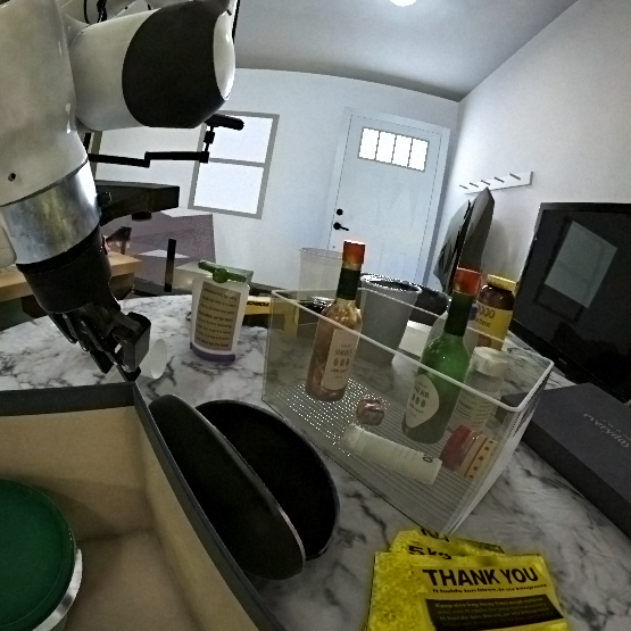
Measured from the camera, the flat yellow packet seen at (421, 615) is 149 mm away.
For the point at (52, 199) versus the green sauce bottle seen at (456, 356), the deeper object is the green sauce bottle seen at (456, 356).
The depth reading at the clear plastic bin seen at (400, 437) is 238 mm.
